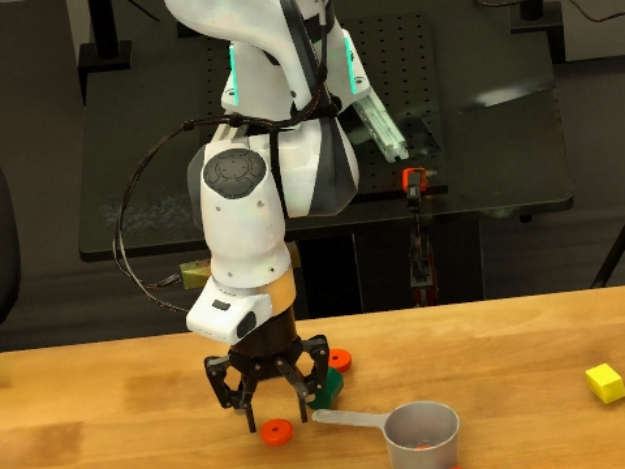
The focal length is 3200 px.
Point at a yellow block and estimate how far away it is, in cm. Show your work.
Location: (602, 386)
Endpoints: (599, 366), (613, 401)
Span in pixels = √((613 − 599)² + (401 − 366)²) = 38 px
True span ≈ 4.3 cm
Distance = focal length × true span ÷ span in pixels = 3200 × 4.3 ÷ 38 = 362.1 cm
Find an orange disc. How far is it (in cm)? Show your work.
Location: (275, 435)
Endpoints: (260, 431), (293, 431)
Span in pixels = 293 − 260 = 33 px
True span ≈ 3.8 cm
Distance = focal length × true span ÷ span in pixels = 3200 × 3.8 ÷ 33 = 368.5 cm
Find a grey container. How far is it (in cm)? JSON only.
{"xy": [401, 434], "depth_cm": 358.0}
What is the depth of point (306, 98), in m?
3.479
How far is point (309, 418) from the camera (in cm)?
365.5
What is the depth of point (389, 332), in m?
3.774
